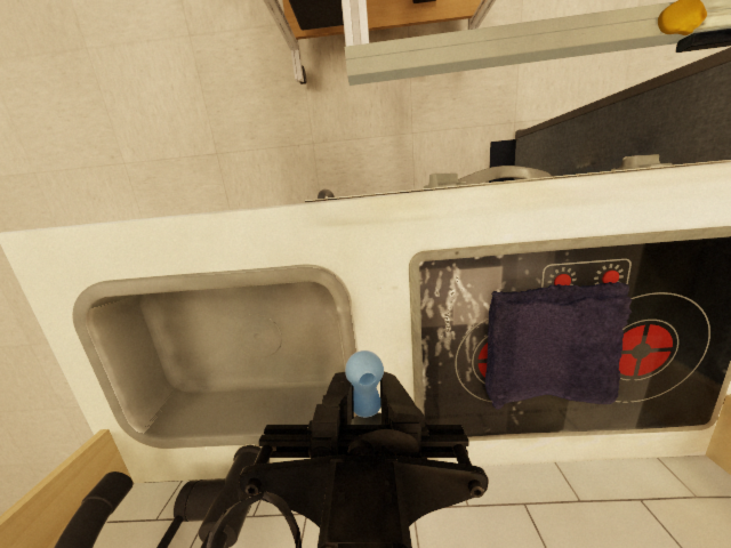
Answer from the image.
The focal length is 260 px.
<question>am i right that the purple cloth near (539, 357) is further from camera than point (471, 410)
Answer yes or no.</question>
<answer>no</answer>
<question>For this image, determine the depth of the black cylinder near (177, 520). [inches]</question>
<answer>approximately 8.6 inches</answer>
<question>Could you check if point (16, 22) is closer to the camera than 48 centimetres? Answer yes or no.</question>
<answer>no</answer>
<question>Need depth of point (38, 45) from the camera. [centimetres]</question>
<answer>approximately 74.6 centimetres</answer>
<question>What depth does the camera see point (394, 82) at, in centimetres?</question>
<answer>approximately 75.5 centimetres</answer>
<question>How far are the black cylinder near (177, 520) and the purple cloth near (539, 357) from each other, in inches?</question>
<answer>approximately 13.0 inches</answer>
